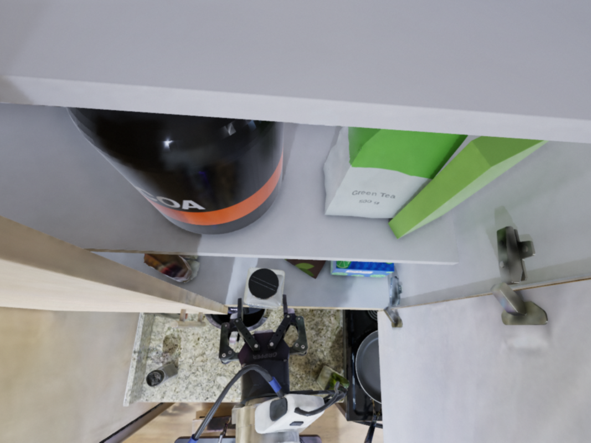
The camera sees the spot at (513, 326) at a depth of 329 mm.
The straight-line distance between the spot at (92, 300) and the spot at (190, 341) is 997 mm.
The scene depth at the spot at (190, 341) is 1288 mm.
From the camera's viewpoint, the farther of the spot at (223, 346) and the spot at (171, 205) is the spot at (223, 346).
The scene depth at the spot at (92, 300) is 392 mm.
From where the picture was taken, the spot at (400, 187) is about 368 mm away.
As far as I can tell, the spot at (279, 145) is 346 mm from the camera.
